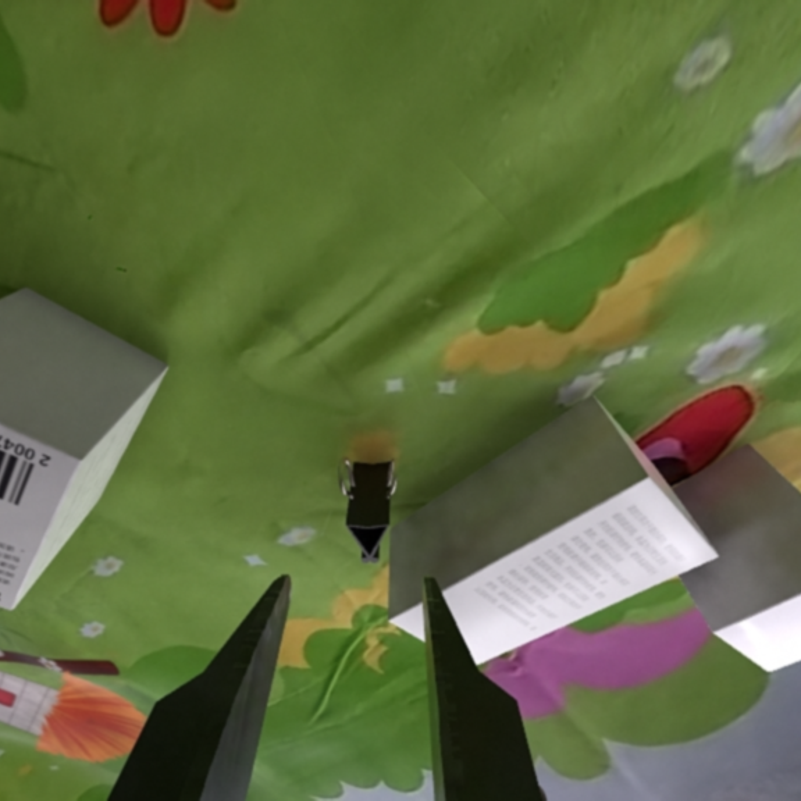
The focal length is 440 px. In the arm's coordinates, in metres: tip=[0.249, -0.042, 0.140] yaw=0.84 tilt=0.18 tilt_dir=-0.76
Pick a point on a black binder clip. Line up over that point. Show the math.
Black binder clip: at (362, 494)
Spot straight below the gripper: (368, 455)
Offset right in the picture ≈ -0.001 m
Offset up in the picture ≈ -0.002 m
Picture right, in the arm's axes = (cos(yaw), sin(yaw)) = (cos(0.84), sin(0.84)) = (0.667, 0.745)
Picture up, in the arm's axes = (-sin(yaw), cos(yaw)) = (-0.745, 0.667)
Move = offset right × picture right + offset up × picture up = -0.001 × (0.667, 0.745) + (-0.002) × (-0.745, 0.667) = (0.001, -0.002) m
New position = tip + move = (0.249, -0.042) + (0.001, -0.002) = (0.250, -0.044) m
Distance to move = √(0.001² + (-0.002)²) = 0.002 m
Lined up before the move (within 0.02 m)? 0.002 < 0.02, so yes
